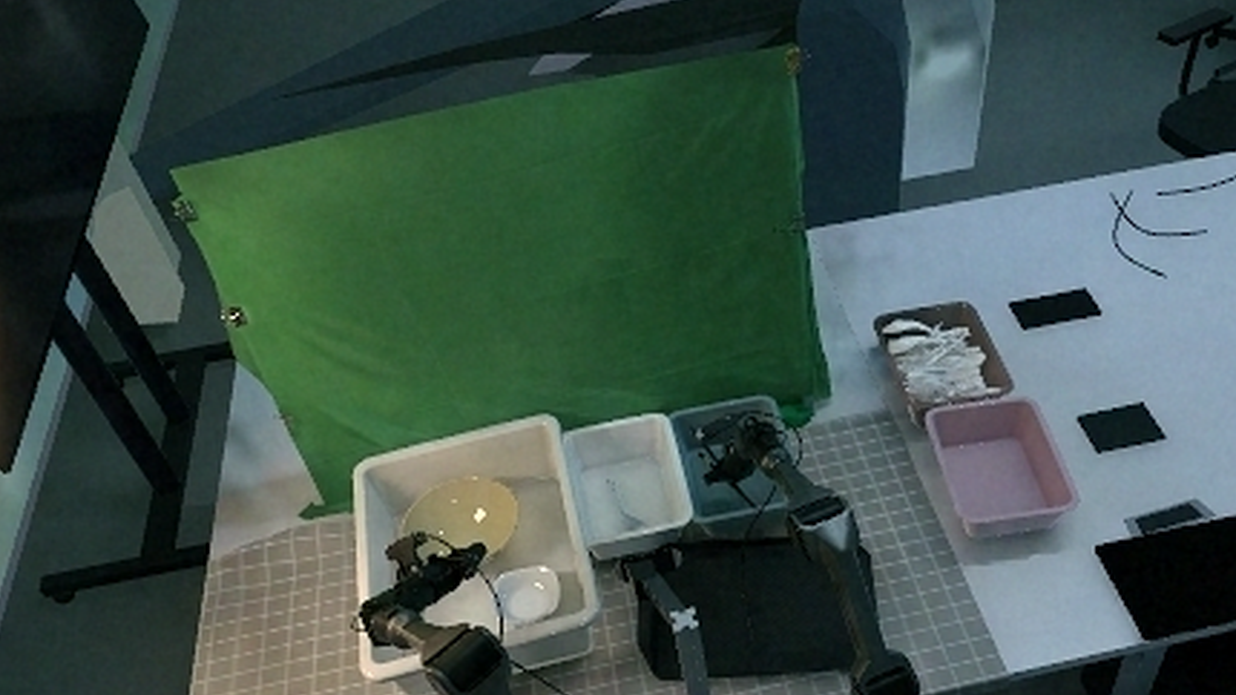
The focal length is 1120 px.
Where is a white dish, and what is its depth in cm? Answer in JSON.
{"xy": [521, 604], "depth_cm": 206.6}
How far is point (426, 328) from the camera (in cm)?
201.6
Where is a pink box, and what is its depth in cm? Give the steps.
Location: (998, 475)
Endpoints: (945, 482), (1057, 445)
Span in the image = √((1057 − 945)² + (482 − 445)²) = 118 px
Physical span ≈ 23.8 cm
Depth = focal length × physical span ÷ span in the image = 1120 × 23.8 ÷ 118 = 225.9 cm
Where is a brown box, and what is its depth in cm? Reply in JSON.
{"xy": [995, 374], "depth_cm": 231.8}
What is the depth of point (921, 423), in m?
2.310
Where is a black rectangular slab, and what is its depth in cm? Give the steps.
Location: (1119, 435)
Endpoints: (1086, 435), (1155, 420)
Span in the image = √((1155 − 1086)² + (435 − 420)²) = 71 px
Physical span ≈ 15.0 cm
Depth = focal length × physical span ÷ span in the image = 1120 × 15.0 ÷ 71 = 236.6 cm
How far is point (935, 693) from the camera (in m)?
1.907
